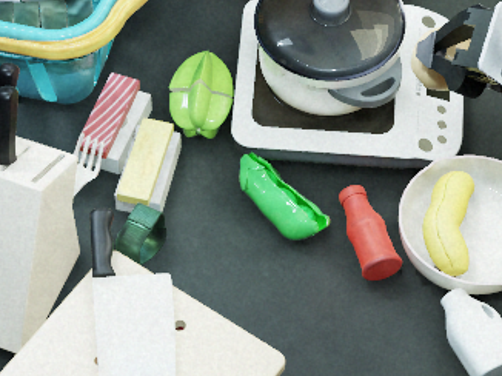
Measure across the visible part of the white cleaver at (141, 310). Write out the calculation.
True size: about 5.4 cm
Endpoints: (94, 314), (173, 309)
Size in pixels = sqrt((173 - 94)^2 + (314 - 309)^2) = 79 px
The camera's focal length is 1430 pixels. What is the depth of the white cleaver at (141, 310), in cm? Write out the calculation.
Depth = focal length * true size / size in pixels = 1430 * 5.4 / 79 = 97.7 cm
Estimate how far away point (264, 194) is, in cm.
111.8
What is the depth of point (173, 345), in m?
0.952
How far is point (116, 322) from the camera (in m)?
0.961
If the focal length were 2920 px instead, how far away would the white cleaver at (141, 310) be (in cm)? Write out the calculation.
Depth = focal length * true size / size in pixels = 2920 * 5.4 / 79 = 199.6 cm
